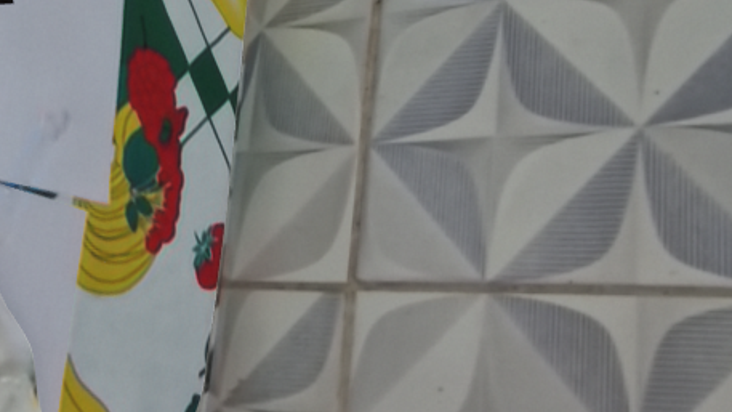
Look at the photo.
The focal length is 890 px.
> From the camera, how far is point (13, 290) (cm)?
44.4
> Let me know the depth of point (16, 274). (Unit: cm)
44.6
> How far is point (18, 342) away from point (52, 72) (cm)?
14.1
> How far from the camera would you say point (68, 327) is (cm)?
47.5
